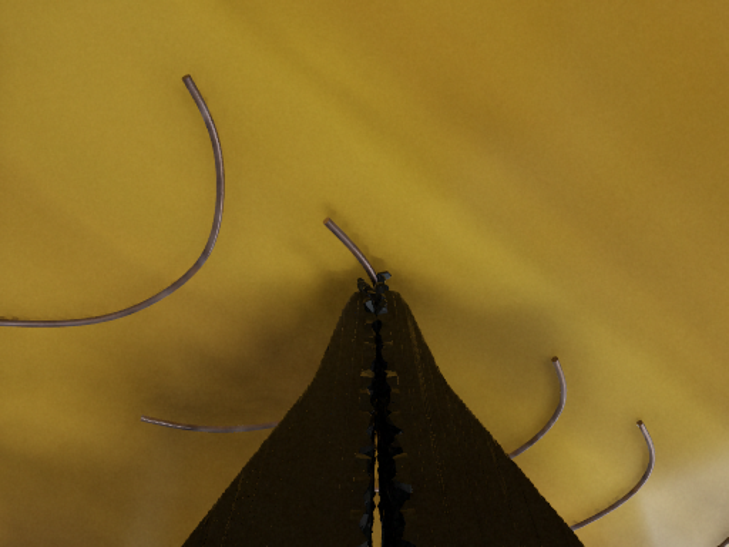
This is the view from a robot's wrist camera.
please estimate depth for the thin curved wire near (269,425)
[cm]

Looks like 17.2 centimeters.

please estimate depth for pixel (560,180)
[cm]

Looks like 13.2 centimeters.

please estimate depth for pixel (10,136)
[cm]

Looks like 12.8 centimeters.

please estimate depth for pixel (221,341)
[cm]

Looks like 16.4 centimeters.

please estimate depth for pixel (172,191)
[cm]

Looks like 13.5 centimeters.

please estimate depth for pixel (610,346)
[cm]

Looks like 16.3 centimeters.

